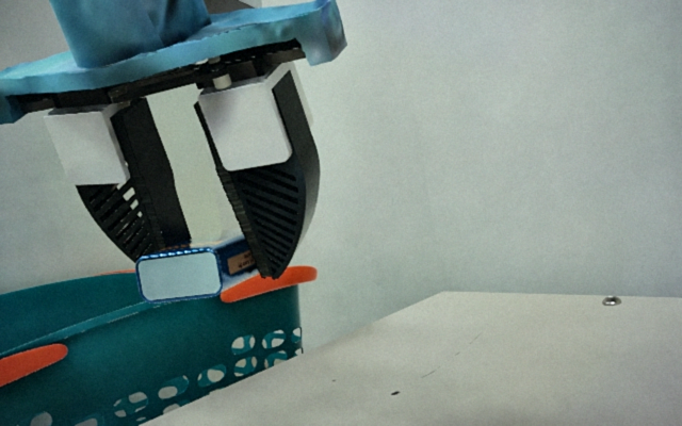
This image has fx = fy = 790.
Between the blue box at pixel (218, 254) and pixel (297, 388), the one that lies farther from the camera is pixel (297, 388).
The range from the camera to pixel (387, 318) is 65.2cm.
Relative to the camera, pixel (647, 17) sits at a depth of 54.8cm.
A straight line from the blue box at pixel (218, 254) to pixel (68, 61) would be 10.7cm long.
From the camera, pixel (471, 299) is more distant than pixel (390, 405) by 21.6cm.
